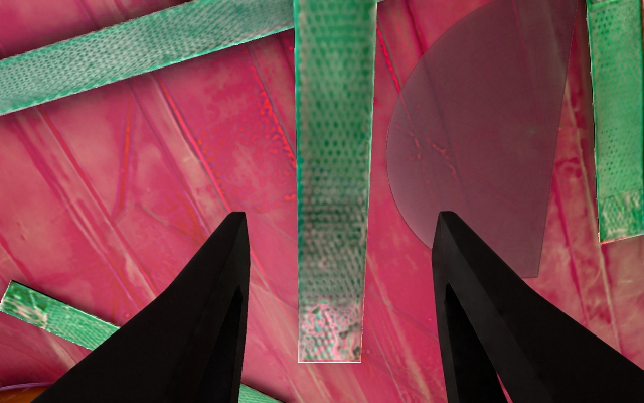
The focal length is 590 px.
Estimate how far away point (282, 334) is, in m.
0.225
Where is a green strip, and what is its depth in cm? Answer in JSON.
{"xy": [320, 113], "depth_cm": 11.4}
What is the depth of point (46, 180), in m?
0.196
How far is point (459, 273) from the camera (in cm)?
10.3
